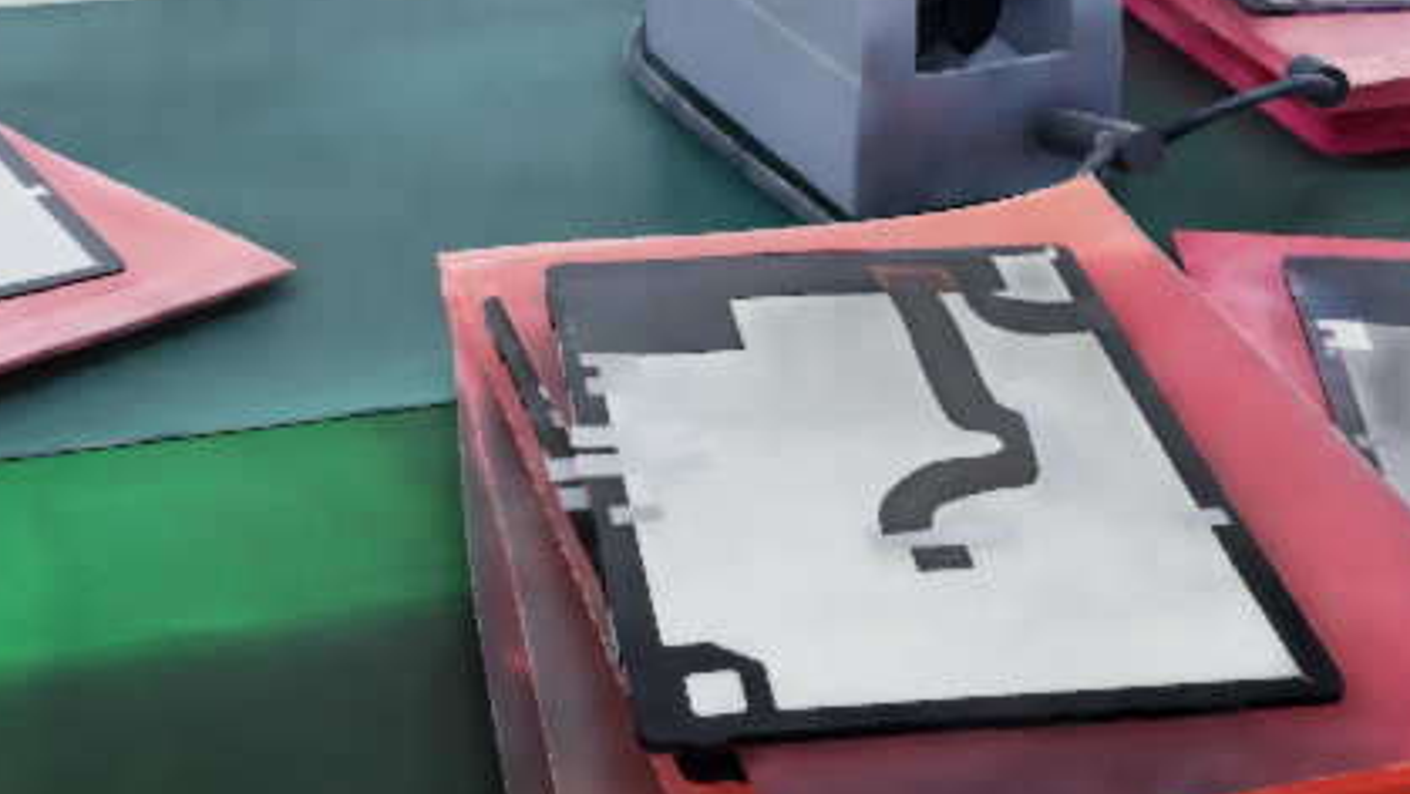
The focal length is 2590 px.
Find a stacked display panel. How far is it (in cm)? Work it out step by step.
Pixel: (1075, 570)
Edges: (593, 513), (1204, 464)
Size in the image = √((1204 − 593)² + (513 − 464)²) = 613 px
Real size ≈ 15.1 cm
Distance = focal length × real size ÷ size in the image = 2590 × 15.1 ÷ 613 = 63.8 cm
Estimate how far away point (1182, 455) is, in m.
0.643
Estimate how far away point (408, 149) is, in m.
0.986
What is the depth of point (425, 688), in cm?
66.3
